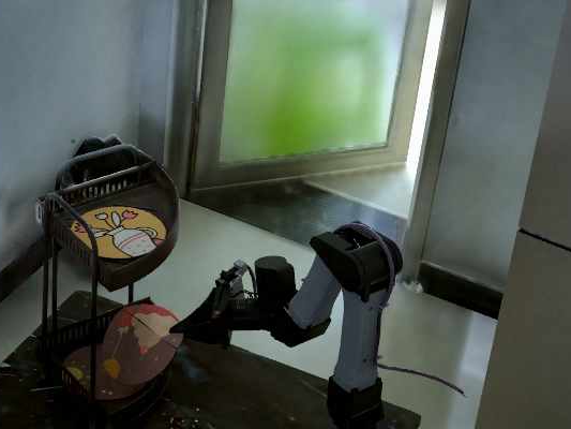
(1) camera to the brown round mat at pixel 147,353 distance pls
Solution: 271 centimeters
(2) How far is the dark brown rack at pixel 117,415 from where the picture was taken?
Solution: 263 centimeters
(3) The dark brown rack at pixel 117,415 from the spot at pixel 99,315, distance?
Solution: 27 centimeters
